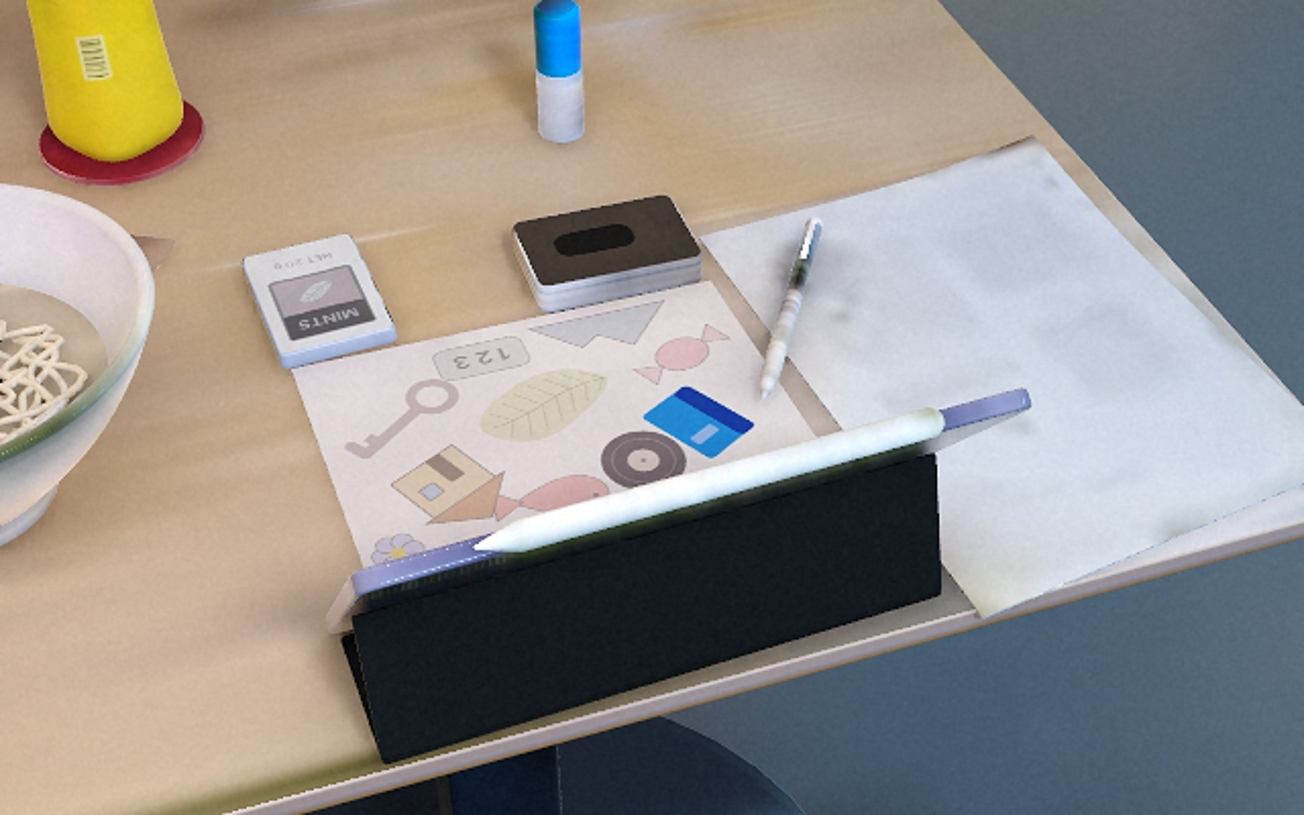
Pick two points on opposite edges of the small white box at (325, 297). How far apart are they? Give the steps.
Real span ≈ 5.9 cm
Edges: (261, 314), (375, 285)
Span in pixels = √((375 - 261)² + (314 - 285)²) = 118 px
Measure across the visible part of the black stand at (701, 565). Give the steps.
Real span ≈ 24.7 cm
Edges: (352, 672), (937, 494)
Span in pixels = √((937 - 352)² + (672 - 494)²) = 611 px
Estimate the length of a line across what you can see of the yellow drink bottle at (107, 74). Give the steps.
Real span ≈ 7.0 cm
Edges: (43, 86), (171, 63)
Span in pixels = √((171 - 43)² + (86 - 63)²) = 130 px
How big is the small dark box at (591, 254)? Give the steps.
Real span ≈ 9.0 cm
Edges: (521, 269), (692, 235)
Span in pixels = √((692 - 521)² + (269 - 235)²) = 174 px
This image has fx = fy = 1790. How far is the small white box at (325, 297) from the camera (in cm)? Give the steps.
Distance from the camera = focal length · real span / span in pixels = 1790 · 5.9 / 118 = 89.5 cm
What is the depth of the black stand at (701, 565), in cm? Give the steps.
Distance from the camera = focal length · real span / span in pixels = 1790 · 24.7 / 611 = 72.4 cm
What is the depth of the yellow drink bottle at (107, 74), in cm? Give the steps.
Distance from the camera = focal length · real span / span in pixels = 1790 · 7.0 / 130 = 96.4 cm
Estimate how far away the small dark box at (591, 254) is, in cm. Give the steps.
Distance from the camera = focal length · real span / span in pixels = 1790 · 9.0 / 174 = 92.6 cm
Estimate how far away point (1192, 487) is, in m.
0.81
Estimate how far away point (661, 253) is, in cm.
91.8
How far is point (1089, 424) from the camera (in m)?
0.84
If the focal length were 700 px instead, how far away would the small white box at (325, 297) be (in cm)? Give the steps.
Distance from the camera = focal length · real span / span in pixels = 700 · 5.9 / 118 = 35.0 cm
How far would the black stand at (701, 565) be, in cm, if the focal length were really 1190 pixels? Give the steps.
Distance from the camera = focal length · real span / span in pixels = 1190 · 24.7 / 611 = 48.1 cm
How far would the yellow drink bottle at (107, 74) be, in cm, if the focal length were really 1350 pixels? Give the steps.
Distance from the camera = focal length · real span / span in pixels = 1350 · 7.0 / 130 = 72.7 cm
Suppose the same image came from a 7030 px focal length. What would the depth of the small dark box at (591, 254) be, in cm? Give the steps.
Distance from the camera = focal length · real span / span in pixels = 7030 · 9.0 / 174 = 363.6 cm
